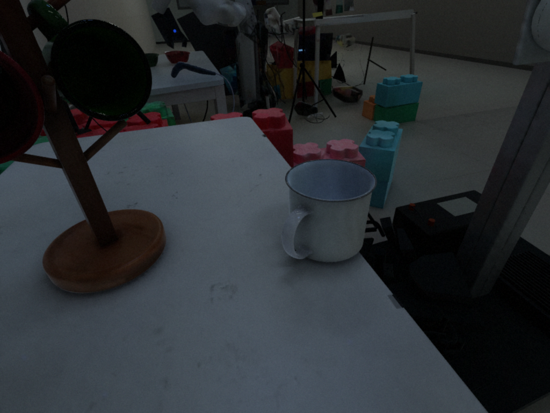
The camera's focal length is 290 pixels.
**Question:** What is the depth value of the white mug at <316, 233>? Use centimetres. Answer in a sentence.
**Answer:** Looking through the camera, the white mug at <316, 233> is about 35.2 cm away.

**Question:** How far would I have to move to get from the white mug at <316, 233> to the spot at <150, 368> in a straight line? Use centimetres. Answer in a sentence.
**Answer:** The direct distance between the white mug at <316, 233> and the spot at <150, 368> works out to 21.7 cm.

**Question:** What's the depth to the green mug at <87, 51>? Use centimetres. Answer in a sentence.
**Answer:** The green mug at <87, 51> appears at a camera distance of 33.7 cm.

**Question:** What's the distance from my viewpoint to the brown wooden mug stand at <76, 261>? Use centimetres. Answer in a sentence.
**Answer:** The camera is separated from the brown wooden mug stand at <76, 261> by 36.2 cm.

**Question:** depth of the spot at <497, 315>
Use centimetres. Answer in a sentence.
**Answer:** The spot at <497, 315> appears at a camera distance of 80.4 cm.

**Question:** Determine whether the spot at <181, 289> is located at a distance greater than 80 cm from the camera.
**Answer:** No.

